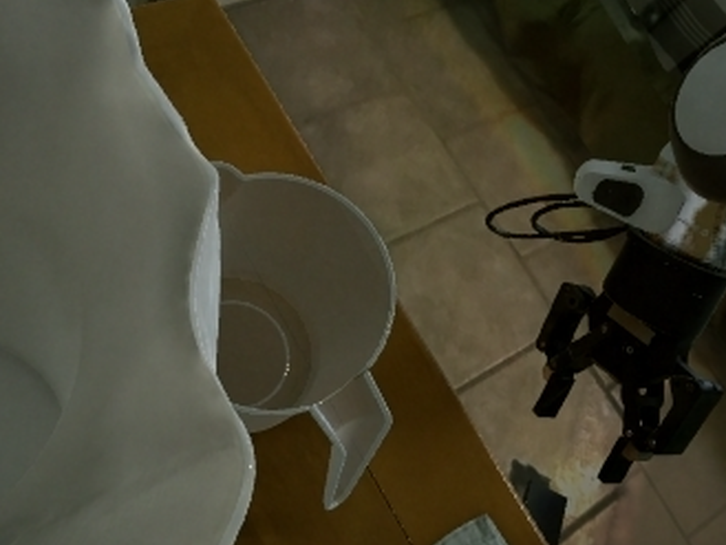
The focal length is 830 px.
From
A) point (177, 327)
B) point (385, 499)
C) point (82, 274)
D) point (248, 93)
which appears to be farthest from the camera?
point (248, 93)

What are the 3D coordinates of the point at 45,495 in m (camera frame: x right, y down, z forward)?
(-0.087, 0.061, 0.230)

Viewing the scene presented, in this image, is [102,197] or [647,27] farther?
[647,27]

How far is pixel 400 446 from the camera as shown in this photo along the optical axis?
546 mm

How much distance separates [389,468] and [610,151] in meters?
1.459

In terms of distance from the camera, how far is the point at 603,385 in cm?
167.3

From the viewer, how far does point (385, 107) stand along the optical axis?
1766 mm

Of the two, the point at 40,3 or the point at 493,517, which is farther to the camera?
the point at 493,517

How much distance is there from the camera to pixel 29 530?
0.715 ft

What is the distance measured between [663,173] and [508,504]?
9.50 inches

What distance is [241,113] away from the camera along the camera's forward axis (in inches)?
23.78

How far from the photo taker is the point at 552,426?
5.245ft

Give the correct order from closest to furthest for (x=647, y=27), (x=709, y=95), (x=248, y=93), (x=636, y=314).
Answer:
(x=709, y=95) → (x=636, y=314) → (x=248, y=93) → (x=647, y=27)

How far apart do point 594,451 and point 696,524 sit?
0.237m

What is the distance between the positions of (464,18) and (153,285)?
186.0 cm

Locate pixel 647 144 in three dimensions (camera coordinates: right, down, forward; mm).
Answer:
(595, -268, 1721)

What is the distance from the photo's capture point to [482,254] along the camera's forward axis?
169.9cm

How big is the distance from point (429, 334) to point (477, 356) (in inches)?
4.12

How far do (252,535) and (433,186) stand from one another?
1.292m

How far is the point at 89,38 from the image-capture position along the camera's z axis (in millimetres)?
236

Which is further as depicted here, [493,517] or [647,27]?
[647,27]

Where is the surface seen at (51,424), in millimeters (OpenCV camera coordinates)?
(-172, 84, 462)

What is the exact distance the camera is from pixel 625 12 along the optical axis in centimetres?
153.2
